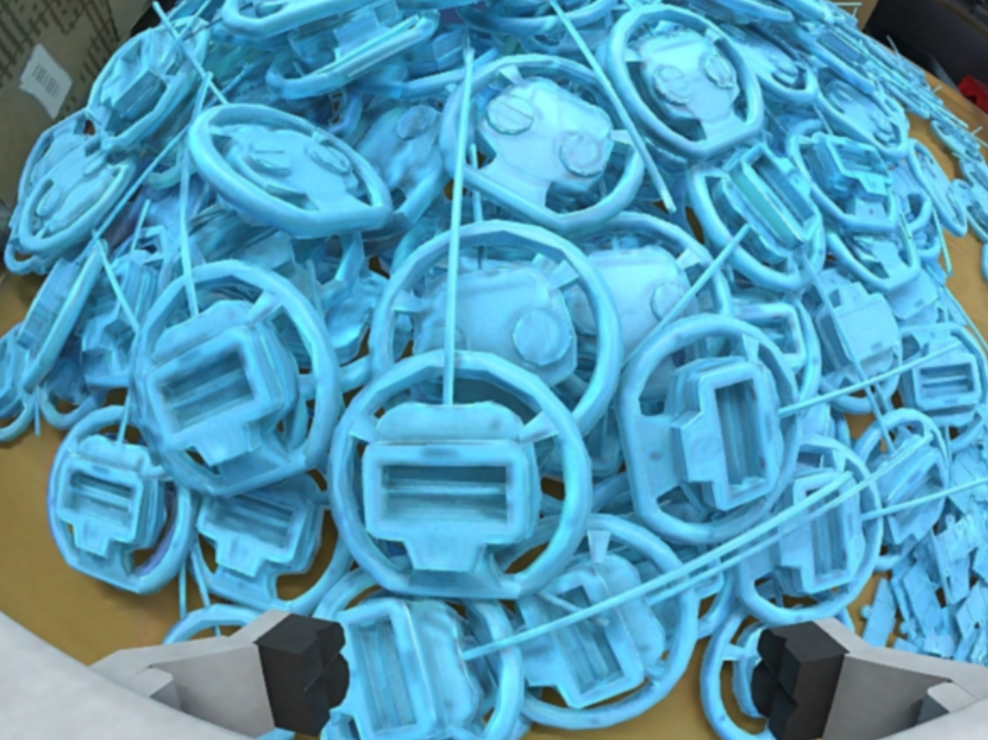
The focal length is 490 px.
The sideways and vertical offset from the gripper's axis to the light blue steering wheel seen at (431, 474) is 0.046 m left and 0.022 m up.
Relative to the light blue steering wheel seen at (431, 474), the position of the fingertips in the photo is lower.
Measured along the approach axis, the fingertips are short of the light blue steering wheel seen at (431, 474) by 0.098 m.
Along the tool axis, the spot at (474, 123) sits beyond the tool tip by 0.138 m.
